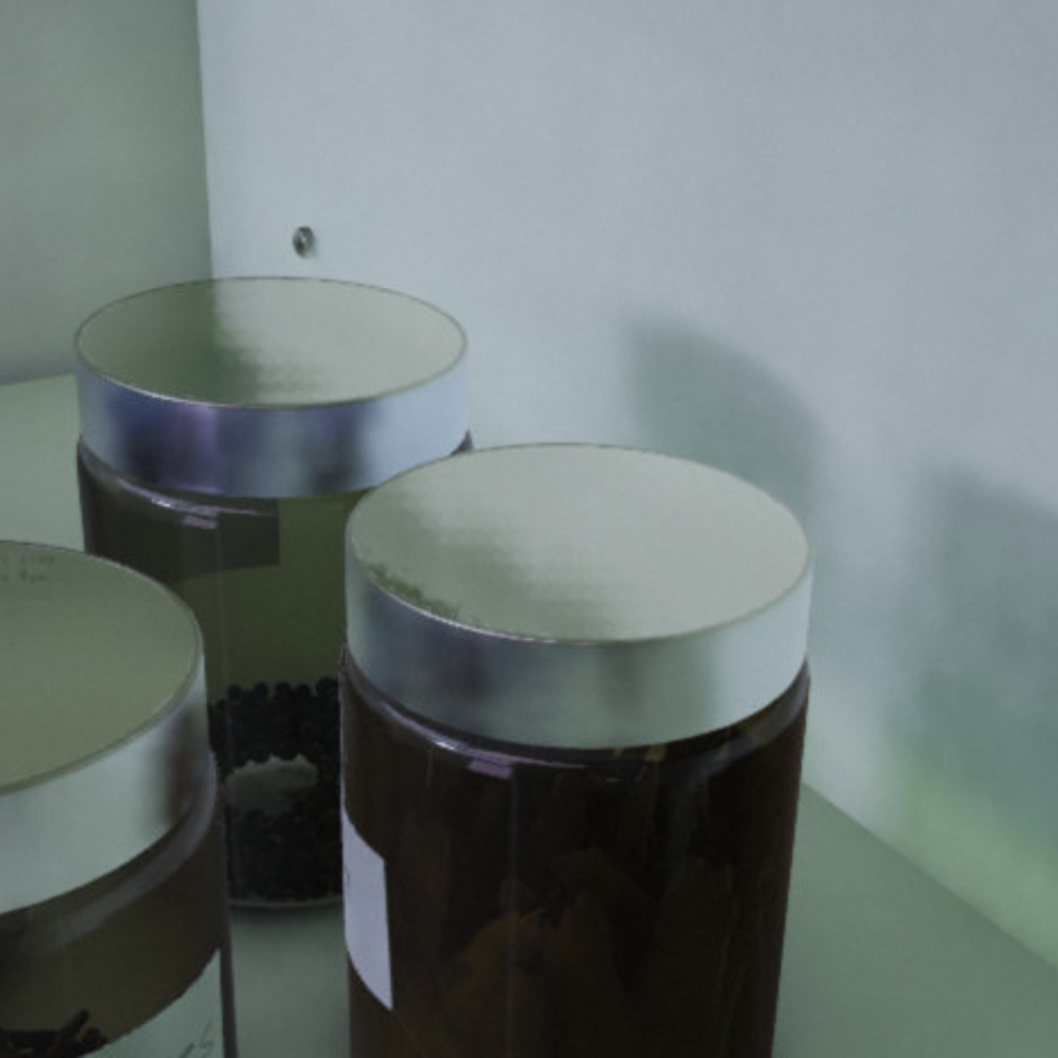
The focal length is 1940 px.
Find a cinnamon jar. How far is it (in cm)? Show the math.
Position in the image: (521, 952)
Endpoints: (345, 918), (783, 935)
Span in the image = √((783 - 345)² + (935 - 918)²) = 438 px
True span ≈ 7.6 cm
Depth = focal length × true span / span in the image = 1940 × 7.6 / 438 = 33.7 cm
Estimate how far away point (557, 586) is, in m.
0.30
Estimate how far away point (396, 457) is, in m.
0.38
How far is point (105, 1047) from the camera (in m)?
0.27
